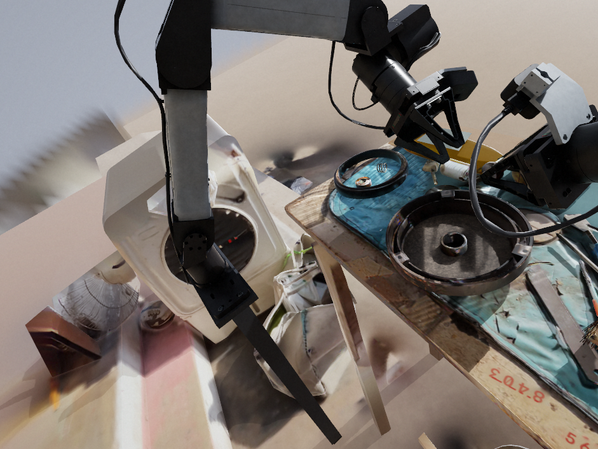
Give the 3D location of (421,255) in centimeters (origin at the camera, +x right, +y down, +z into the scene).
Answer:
(18.4, 4.7, 50.5)

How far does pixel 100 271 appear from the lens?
4.739ft

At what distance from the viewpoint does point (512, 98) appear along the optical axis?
1.071 ft

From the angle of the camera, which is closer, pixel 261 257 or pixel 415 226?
pixel 415 226

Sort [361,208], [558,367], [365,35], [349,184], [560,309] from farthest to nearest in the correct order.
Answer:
[349,184] > [361,208] > [365,35] > [560,309] > [558,367]

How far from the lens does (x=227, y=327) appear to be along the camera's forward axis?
159.8cm

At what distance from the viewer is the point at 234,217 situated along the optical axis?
134.2 cm

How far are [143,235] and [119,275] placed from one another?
0.45 m

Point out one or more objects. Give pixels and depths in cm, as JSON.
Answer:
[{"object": "grey flat steel bar", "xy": [555, 309], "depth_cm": 40.2}, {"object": "black ring", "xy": [371, 191], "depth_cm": 65.7}]

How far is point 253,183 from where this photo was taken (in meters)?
1.26

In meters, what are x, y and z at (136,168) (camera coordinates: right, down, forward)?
(-0.626, -0.213, 1.267)

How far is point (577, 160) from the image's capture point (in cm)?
31.2

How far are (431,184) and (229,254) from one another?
97.8cm

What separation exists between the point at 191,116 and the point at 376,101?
0.27m

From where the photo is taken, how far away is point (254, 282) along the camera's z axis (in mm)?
1505

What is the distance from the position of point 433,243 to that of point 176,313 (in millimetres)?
1198

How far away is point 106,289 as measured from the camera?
1.41 meters

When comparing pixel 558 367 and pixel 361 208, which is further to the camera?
pixel 361 208
